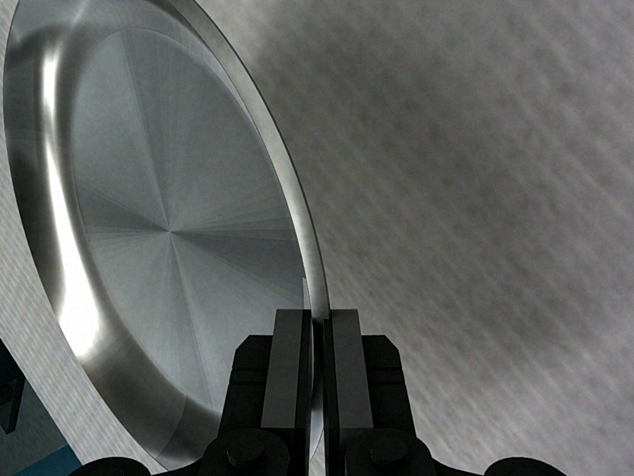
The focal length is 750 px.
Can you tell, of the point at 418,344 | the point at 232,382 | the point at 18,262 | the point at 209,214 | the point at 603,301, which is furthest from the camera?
the point at 18,262

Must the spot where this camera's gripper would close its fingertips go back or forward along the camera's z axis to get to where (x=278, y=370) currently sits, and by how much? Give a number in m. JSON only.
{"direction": "back", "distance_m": 0.019}

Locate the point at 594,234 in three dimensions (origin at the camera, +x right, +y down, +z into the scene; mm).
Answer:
(73, -1, 196)

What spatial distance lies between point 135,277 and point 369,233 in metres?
0.080

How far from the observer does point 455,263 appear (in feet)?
0.756

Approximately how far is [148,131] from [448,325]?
11.4 centimetres

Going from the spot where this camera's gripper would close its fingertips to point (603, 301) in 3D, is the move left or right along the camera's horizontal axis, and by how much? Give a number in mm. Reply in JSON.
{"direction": "right", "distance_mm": 77}

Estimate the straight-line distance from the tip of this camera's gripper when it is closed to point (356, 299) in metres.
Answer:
0.125

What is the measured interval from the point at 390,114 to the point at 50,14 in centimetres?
10.0

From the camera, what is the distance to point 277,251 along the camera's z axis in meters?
0.162

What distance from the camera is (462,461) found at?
0.840 ft

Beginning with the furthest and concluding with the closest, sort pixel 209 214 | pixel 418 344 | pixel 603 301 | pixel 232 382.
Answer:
pixel 418 344 → pixel 603 301 → pixel 209 214 → pixel 232 382

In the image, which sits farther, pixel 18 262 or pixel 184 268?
pixel 18 262

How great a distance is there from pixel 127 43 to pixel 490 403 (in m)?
0.154

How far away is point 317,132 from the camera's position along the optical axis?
253mm

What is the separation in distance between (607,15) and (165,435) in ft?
0.532

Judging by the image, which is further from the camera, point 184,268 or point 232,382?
point 184,268

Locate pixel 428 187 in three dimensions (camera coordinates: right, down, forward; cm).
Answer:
(3.4, -1.5, 22.8)

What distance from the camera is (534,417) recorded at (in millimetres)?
229

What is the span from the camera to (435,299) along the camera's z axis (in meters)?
0.241

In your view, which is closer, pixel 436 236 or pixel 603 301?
pixel 603 301

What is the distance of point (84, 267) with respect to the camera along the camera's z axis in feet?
0.775

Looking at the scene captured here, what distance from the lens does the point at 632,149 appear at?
7.15 inches

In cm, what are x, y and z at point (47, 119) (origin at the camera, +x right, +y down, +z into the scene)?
(-7.9, -3.5, 22.0)

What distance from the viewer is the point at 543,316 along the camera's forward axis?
0.704ft

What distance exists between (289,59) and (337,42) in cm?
2.3

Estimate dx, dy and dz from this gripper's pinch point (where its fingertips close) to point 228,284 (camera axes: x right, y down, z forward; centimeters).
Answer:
(-2.1, -1.4, 3.8)
